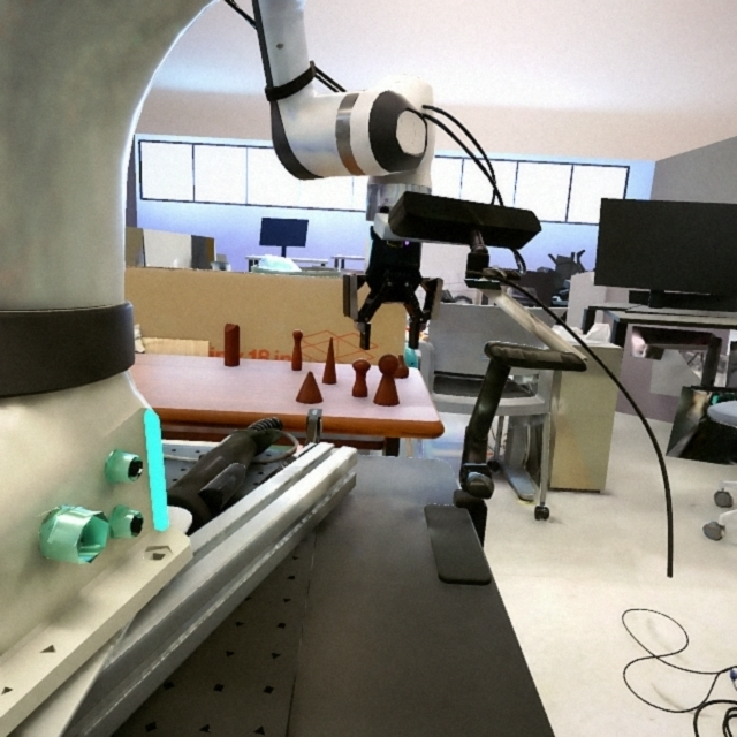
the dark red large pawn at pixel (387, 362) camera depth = 80 centimetres
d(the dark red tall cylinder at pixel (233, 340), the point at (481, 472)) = 59 centimetres
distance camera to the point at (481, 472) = 53 centimetres
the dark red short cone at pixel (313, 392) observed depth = 81 centimetres
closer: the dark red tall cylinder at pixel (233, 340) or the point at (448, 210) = The point at (448, 210)
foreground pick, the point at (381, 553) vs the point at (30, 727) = The point at (30, 727)
